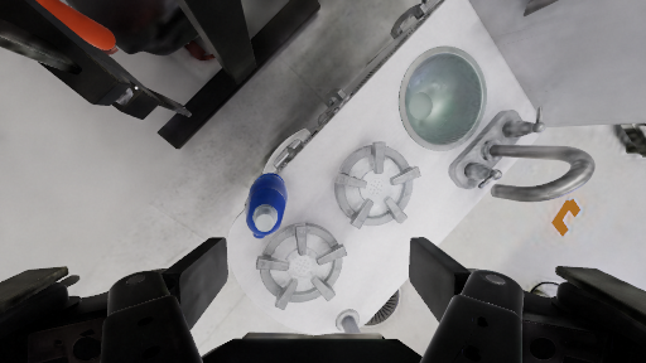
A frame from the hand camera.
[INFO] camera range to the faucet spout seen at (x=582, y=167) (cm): 26.2
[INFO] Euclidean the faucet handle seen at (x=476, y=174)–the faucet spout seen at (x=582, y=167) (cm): 12.6
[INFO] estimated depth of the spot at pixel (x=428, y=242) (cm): 10.0
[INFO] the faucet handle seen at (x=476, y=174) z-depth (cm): 38.1
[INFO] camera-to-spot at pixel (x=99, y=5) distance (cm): 38.6
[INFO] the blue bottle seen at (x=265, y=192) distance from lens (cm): 26.2
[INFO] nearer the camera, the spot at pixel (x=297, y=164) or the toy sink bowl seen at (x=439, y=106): spot at pixel (x=297, y=164)
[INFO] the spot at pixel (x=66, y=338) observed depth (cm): 5.6
